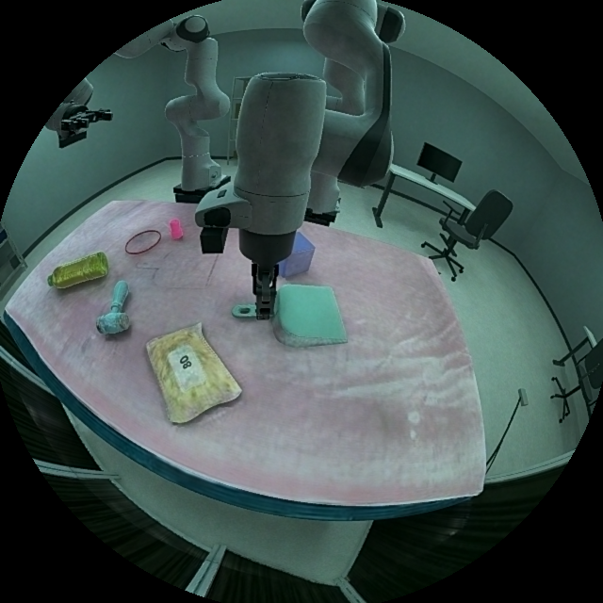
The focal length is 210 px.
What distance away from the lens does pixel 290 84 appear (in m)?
0.112

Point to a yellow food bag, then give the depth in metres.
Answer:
(190, 370), 0.269 metres

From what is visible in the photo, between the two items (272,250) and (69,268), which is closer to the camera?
(272,250)

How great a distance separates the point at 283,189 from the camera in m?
0.188

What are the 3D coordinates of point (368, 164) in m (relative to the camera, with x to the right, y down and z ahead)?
(0.078, -0.159, 0.206)

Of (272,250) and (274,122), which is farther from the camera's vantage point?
(272,250)

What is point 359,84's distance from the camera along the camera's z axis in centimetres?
33.4

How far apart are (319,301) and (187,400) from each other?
0.966 ft

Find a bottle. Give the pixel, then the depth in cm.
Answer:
(85,269), 31.7 cm

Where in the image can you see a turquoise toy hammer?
[118,323]

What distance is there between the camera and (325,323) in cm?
38.6

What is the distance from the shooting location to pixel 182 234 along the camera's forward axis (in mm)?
509

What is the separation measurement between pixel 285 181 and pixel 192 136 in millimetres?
691

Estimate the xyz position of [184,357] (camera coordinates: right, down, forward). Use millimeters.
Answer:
(-175, 84, 281)

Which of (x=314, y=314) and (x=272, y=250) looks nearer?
(x=272, y=250)

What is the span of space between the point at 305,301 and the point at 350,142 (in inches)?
11.08

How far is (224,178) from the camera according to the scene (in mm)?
787

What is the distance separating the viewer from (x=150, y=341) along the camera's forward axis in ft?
0.975

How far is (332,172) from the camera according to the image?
24.3cm

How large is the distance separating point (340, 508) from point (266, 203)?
38.8 centimetres

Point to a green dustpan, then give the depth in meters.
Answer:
(306, 317), 0.379 meters
